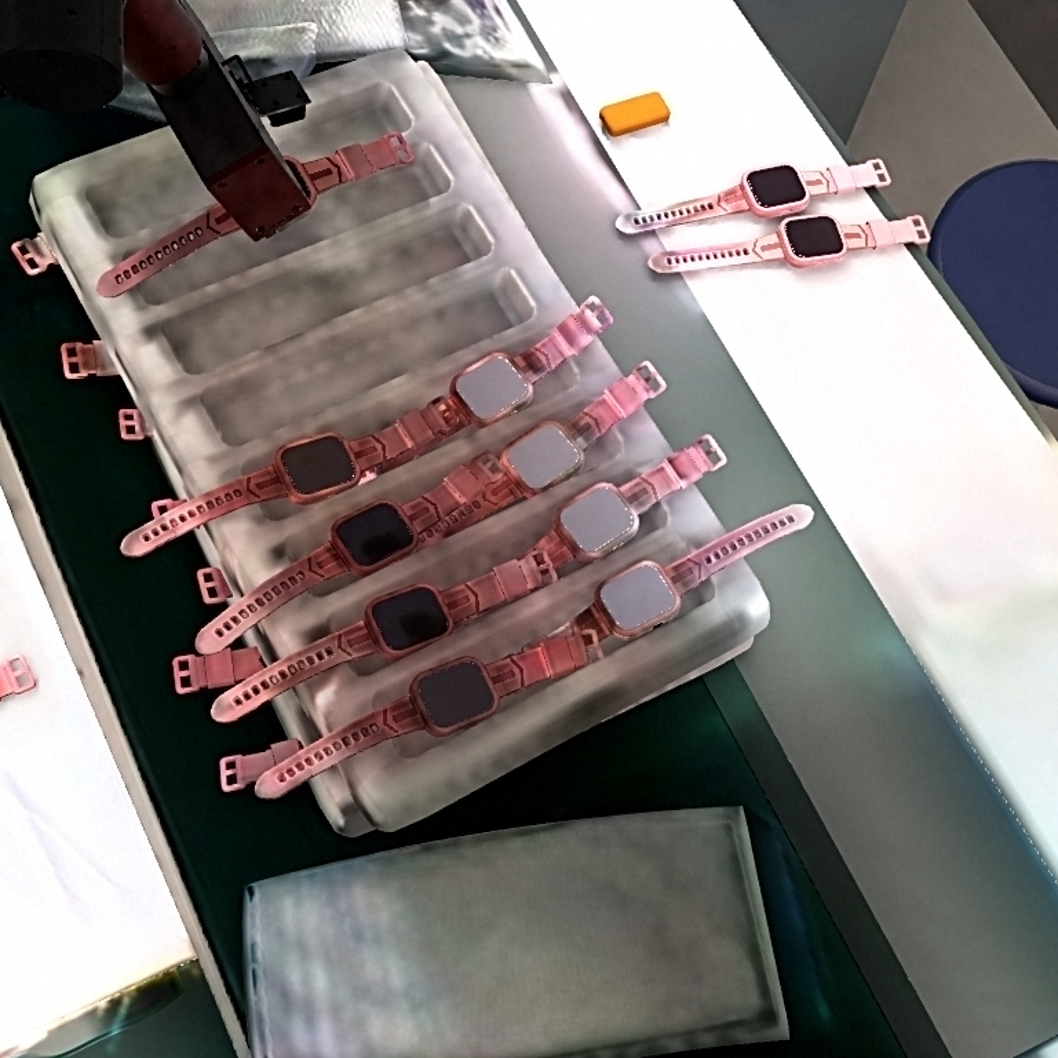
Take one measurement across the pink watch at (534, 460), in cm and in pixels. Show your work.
Actual size ~ 4.3 cm
Edges: (520, 436), (549, 487)
Size in pixels = sqrt((549 - 520)**2 + (487 - 436)**2) = 59 px
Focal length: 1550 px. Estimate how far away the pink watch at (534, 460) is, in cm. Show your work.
Distance from the camera = focal length * actual size / size in pixels = 1550 * 4.3 / 59 = 113.0 cm
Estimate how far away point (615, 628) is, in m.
1.026
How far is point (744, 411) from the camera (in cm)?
118.6
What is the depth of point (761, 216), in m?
1.252
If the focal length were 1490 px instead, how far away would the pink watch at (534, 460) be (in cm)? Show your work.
Distance from the camera = focal length * actual size / size in pixels = 1490 * 4.3 / 59 = 108.6 cm
